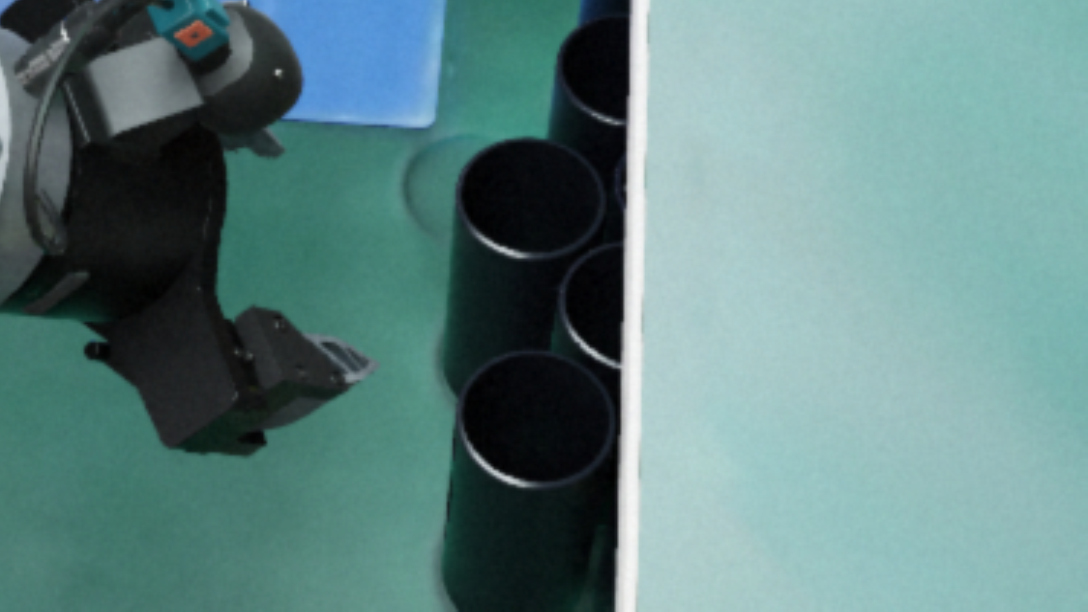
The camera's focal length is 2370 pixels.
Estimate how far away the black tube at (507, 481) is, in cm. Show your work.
Actual size ≈ 5.0 cm
Endpoints: (450, 476), (602, 490)
Size in the image = √((602 - 450)² + (490 - 476)²) = 153 px
Distance from the camera = focal length · actual size / size in the image = 2370 · 5.0 / 153 = 77.5 cm
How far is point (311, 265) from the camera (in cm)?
93.0
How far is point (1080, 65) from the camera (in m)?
0.49
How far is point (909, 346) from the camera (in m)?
0.45
